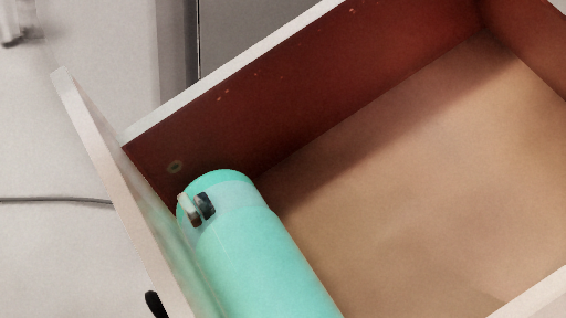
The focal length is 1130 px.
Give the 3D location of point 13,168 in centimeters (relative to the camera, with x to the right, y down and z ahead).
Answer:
(-36.5, 1.3, 153.1)

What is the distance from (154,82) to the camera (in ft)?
4.18

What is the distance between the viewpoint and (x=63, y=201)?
1.48 m

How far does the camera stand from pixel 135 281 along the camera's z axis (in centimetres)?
137.3

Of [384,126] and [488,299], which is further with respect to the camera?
[384,126]

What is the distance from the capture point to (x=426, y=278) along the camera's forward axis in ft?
2.44

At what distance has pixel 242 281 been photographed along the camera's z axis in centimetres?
71.7

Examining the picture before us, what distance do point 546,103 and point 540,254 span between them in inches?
4.98

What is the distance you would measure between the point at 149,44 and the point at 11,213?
0.36 meters

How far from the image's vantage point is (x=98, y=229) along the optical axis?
1.44 meters

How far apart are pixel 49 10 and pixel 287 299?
103.4 cm

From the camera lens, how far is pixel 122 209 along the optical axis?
2.186ft

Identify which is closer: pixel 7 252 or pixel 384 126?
pixel 384 126

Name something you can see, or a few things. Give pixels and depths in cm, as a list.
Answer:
- teal water bottle [247,257]: 72.6 cm

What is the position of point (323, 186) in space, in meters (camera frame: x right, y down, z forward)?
(0.030, 0.020, 0.827)

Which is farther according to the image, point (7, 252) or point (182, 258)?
point (7, 252)

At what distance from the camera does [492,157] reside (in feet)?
2.57

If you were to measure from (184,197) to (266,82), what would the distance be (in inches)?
4.06
